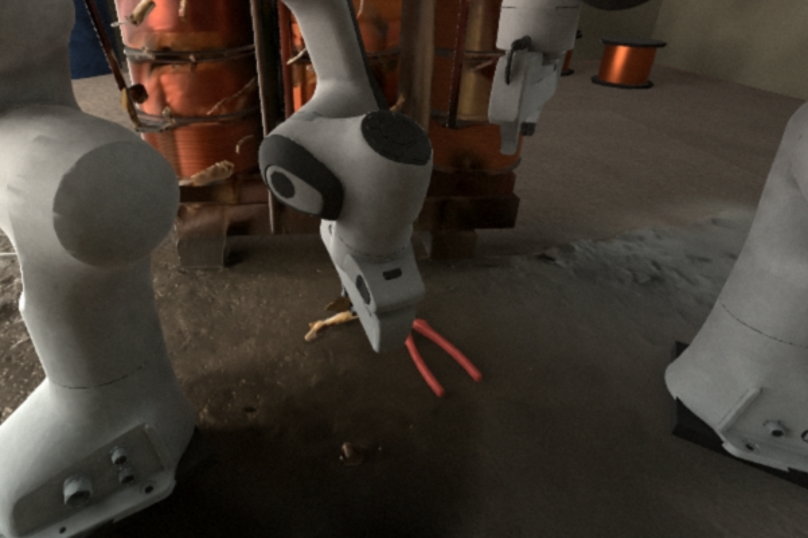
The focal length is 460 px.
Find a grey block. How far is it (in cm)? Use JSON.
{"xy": [192, 254], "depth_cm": 86.2}
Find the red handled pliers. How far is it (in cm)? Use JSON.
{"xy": [476, 375], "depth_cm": 62.7}
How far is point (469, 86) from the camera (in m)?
0.776
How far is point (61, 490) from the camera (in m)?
0.432
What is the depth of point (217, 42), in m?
0.725
